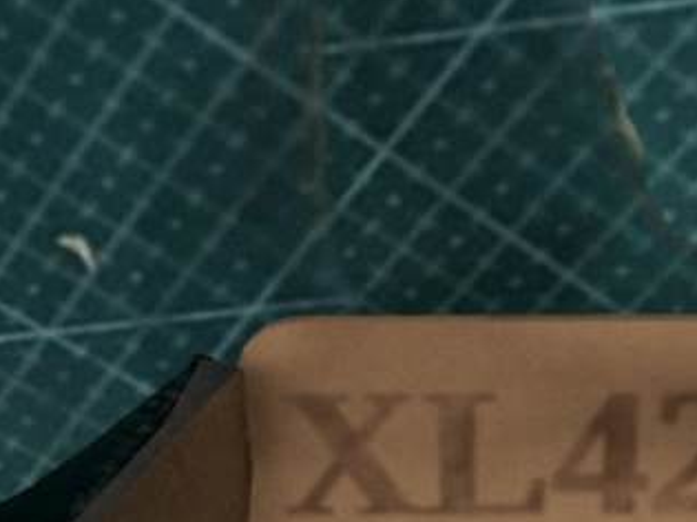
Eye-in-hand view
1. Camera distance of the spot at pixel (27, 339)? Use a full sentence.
The range from the camera to the spot at pixel (27, 339) is 19.5 centimeters.
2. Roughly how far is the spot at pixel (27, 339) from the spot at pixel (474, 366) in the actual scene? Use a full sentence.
The distance separating the spot at pixel (27, 339) and the spot at pixel (474, 366) is roughly 7.5 centimeters.
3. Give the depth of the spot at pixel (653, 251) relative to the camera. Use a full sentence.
The distance from the camera to the spot at pixel (653, 251) is 18.0 centimeters.
